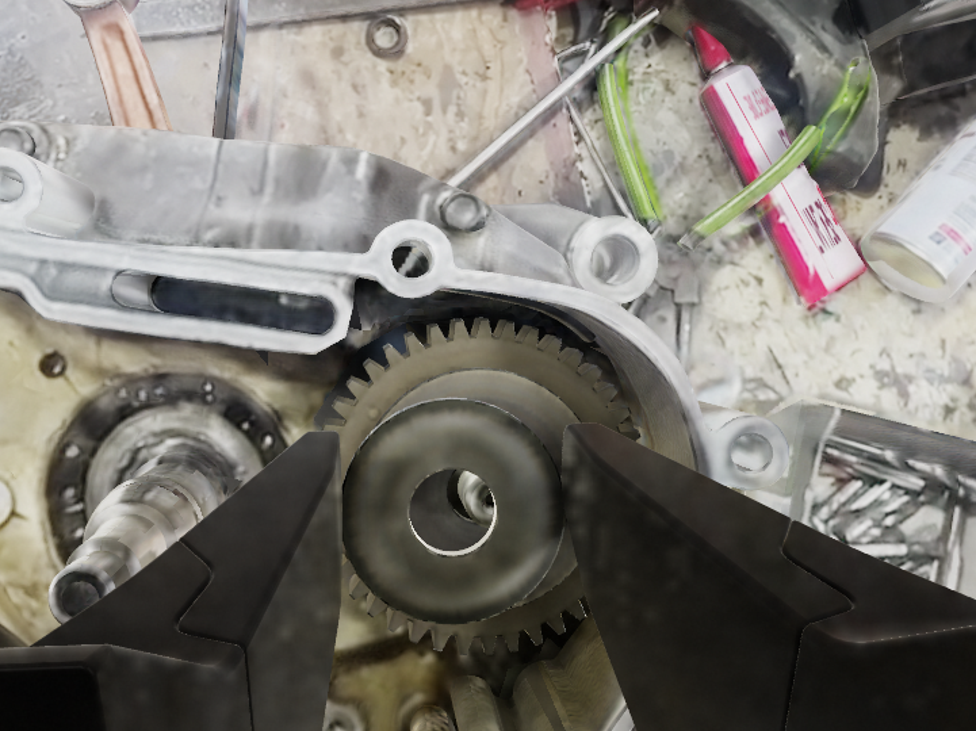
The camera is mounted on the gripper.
How far do the fingertips need to slide left or right to match up with the white spray can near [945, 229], in inches?
Answer: 8.9in right
How far ahead of the fingertips, along the gripper's axis, is the white spray can, in inches?
Answer: 9.3in
